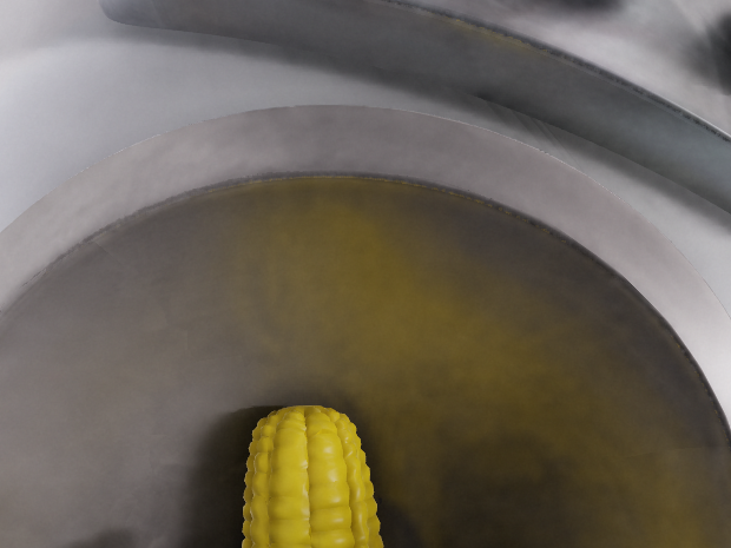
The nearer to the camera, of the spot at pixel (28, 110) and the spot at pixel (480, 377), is the spot at pixel (28, 110).
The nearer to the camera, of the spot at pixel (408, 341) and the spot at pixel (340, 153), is the spot at pixel (340, 153).
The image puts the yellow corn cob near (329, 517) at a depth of 8 centimetres.
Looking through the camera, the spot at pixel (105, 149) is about 7 centimetres away.
